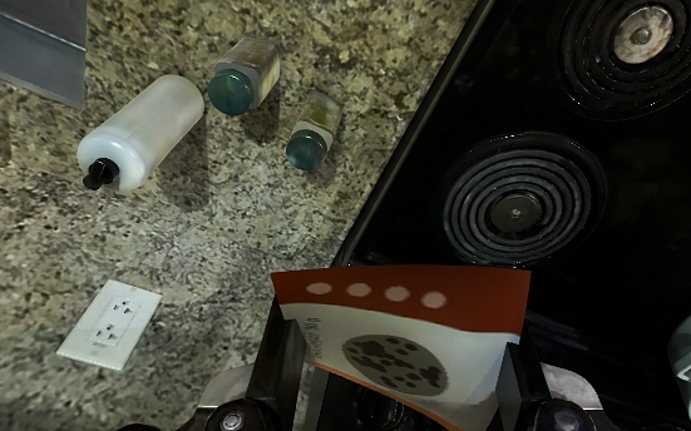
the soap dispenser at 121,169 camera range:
458 mm
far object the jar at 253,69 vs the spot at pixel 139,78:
the spot at pixel 139,78
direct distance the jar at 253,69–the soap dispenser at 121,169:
163 mm
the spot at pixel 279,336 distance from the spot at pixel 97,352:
514 mm
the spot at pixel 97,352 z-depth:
538 mm
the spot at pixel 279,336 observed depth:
118 mm
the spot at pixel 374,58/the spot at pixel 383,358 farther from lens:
the spot at pixel 374,58
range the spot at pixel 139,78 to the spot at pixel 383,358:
578 mm
